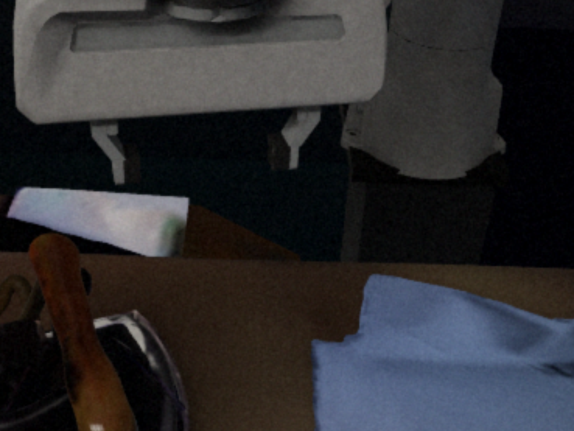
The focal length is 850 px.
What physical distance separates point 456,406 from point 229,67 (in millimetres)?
333

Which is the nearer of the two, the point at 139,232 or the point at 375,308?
the point at 375,308

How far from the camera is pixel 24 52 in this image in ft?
1.35

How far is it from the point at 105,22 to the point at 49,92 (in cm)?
4.6

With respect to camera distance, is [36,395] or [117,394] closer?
[117,394]

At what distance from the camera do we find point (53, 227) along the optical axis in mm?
1215

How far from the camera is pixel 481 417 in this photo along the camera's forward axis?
24.82 inches

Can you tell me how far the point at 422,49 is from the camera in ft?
2.74

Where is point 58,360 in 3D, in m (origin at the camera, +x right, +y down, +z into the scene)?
(-0.156, 0.099, 0.583)

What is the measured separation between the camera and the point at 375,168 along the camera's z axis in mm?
896

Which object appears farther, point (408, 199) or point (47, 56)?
point (408, 199)

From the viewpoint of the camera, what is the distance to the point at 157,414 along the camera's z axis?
585 millimetres

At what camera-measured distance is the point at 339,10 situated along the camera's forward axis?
1.468 feet

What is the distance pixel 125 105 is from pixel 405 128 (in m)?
0.48

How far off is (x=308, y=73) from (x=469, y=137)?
1.514 feet

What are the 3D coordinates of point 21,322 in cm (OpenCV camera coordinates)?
(-18.6, 7.5, 59.7)

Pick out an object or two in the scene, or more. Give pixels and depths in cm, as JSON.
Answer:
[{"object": "silver steam iron", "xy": [59, 391], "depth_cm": 52.0}]

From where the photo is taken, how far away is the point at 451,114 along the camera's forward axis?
2.840ft
